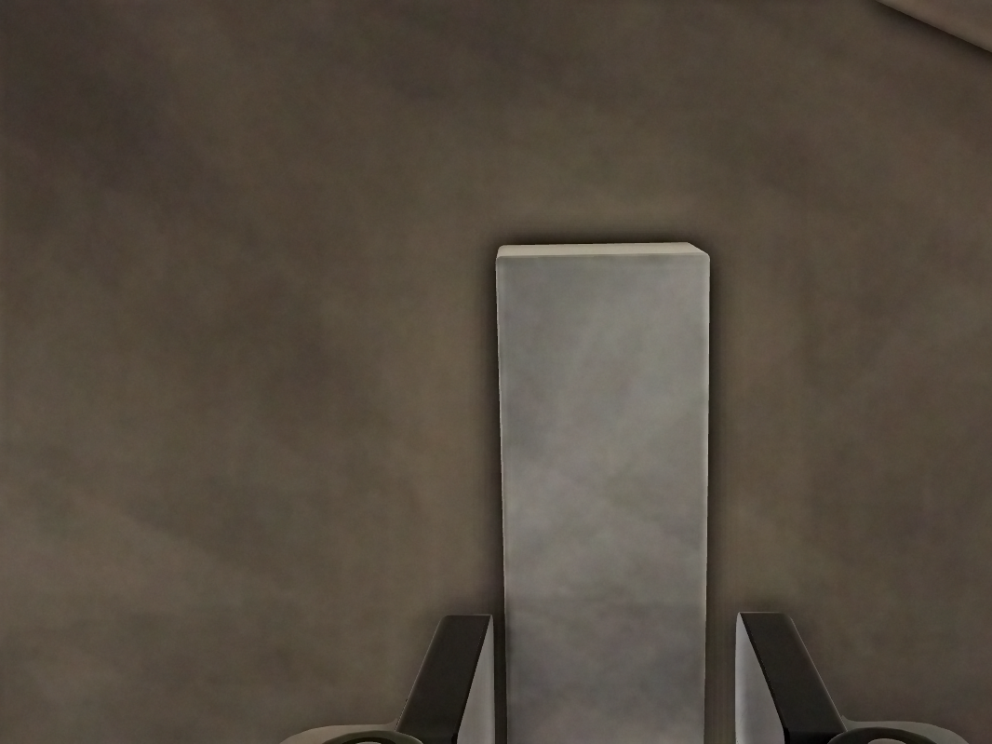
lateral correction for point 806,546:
Right by 27 millimeters.
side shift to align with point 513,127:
Left by 13 millimeters.
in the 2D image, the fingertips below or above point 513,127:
Below.
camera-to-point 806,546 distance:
157 millimeters.
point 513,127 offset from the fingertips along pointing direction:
10 millimeters.
